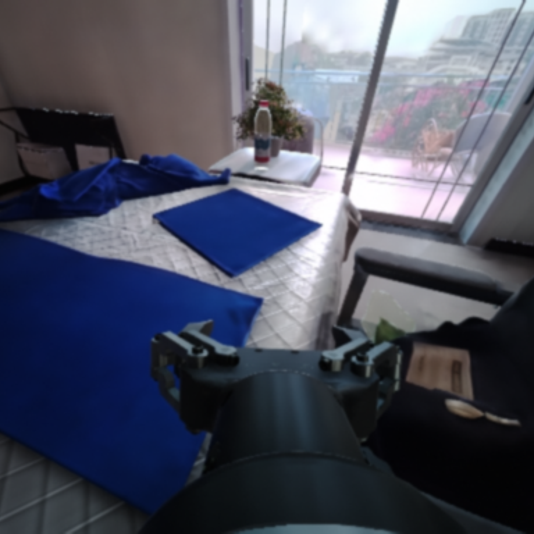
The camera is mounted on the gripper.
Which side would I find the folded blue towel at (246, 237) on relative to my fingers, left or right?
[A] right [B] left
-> B
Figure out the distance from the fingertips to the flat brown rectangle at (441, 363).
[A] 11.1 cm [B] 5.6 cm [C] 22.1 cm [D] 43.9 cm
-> D
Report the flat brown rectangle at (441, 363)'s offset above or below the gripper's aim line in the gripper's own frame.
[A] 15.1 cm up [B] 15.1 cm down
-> B
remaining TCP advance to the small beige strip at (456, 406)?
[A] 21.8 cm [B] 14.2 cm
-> B
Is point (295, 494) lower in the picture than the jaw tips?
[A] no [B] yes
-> B
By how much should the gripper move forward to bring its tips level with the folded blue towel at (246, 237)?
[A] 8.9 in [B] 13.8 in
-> B
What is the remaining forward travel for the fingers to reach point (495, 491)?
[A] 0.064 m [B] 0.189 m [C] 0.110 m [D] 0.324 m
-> C
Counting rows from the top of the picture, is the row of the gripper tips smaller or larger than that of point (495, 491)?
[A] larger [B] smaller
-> B
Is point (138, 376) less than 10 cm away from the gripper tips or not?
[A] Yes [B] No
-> B
